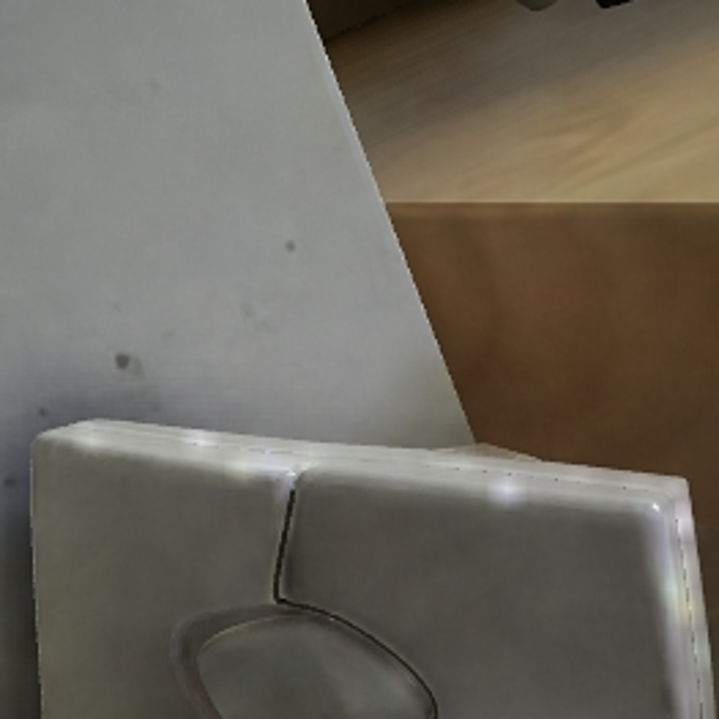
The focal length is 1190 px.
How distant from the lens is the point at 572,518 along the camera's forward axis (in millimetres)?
102

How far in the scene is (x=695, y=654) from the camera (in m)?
0.105

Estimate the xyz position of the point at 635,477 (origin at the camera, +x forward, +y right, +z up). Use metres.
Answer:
(0.108, 0.025, -0.011)

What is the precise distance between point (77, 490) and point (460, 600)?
1.74 inches

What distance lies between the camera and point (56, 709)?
0.133m

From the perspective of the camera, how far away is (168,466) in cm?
11.9

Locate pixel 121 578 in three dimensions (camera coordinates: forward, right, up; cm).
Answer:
(12.4, -2.5, -2.3)

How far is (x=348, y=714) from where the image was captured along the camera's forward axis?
0.370ft

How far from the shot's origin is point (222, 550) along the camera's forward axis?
11.6cm

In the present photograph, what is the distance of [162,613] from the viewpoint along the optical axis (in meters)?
0.122

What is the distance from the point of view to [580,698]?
103 millimetres

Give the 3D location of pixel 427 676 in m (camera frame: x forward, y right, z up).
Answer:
(0.109, 0.006, -0.029)

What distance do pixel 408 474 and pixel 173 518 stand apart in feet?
0.084

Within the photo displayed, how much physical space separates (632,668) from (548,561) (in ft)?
0.039

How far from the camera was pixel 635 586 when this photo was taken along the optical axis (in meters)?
0.100
